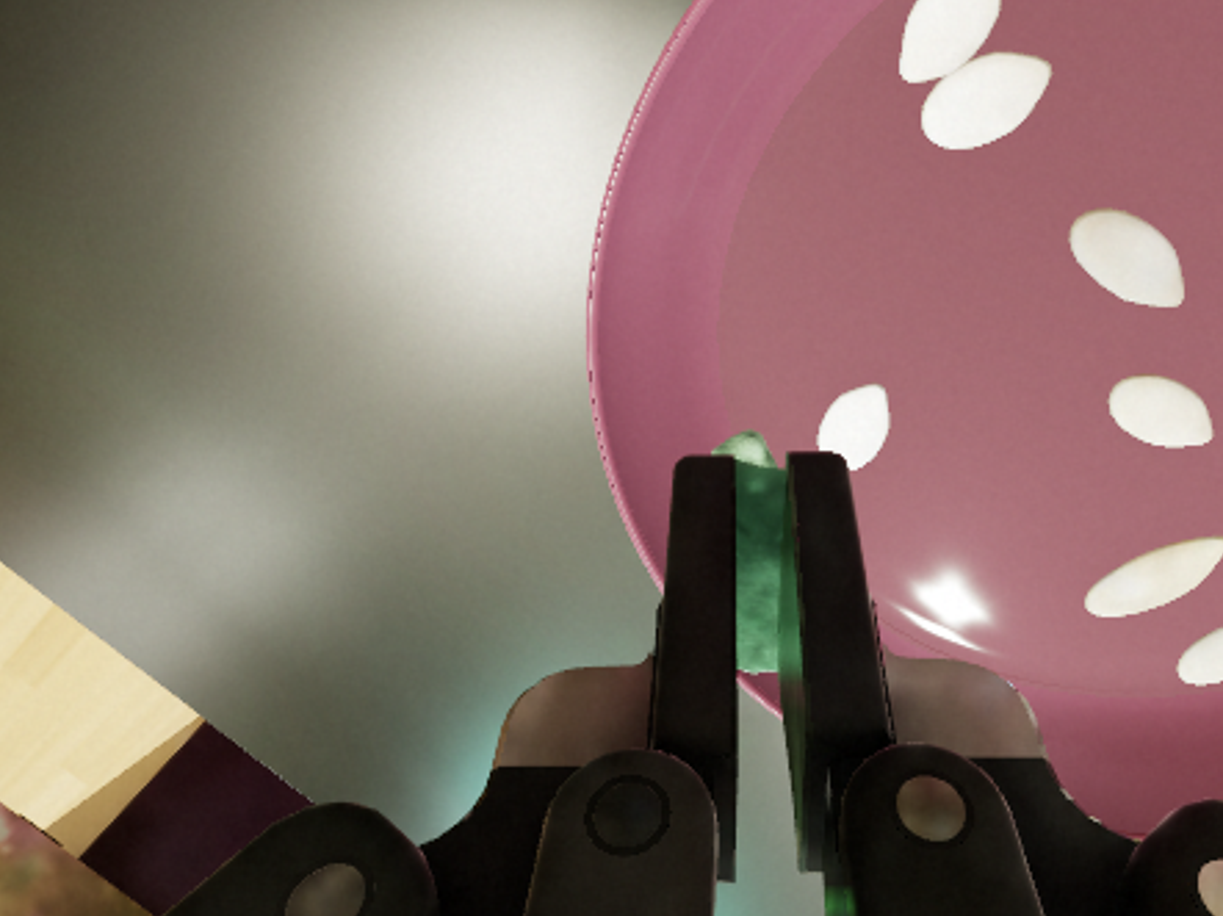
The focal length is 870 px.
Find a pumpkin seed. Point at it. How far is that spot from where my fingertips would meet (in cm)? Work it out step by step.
Where the fingertips would meet: pixel (759, 520), depth ≈ 10.4 cm
Pumpkin seed: pixel (1174, 408), depth ≈ 14.7 cm
Forward = object depth - fingertip depth = 14.7 - 10.4 = 4.3 cm
Right of the fingertips ≈ 7.1 cm
Down from the fingertips ≈ -1.3 cm
Total distance = √(forward² + right² + down²) = √(4.3² + 7.1² + (-1.3)²) = 8.4 cm
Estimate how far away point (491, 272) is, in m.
0.164
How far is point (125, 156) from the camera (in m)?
0.166
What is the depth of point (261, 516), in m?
0.200
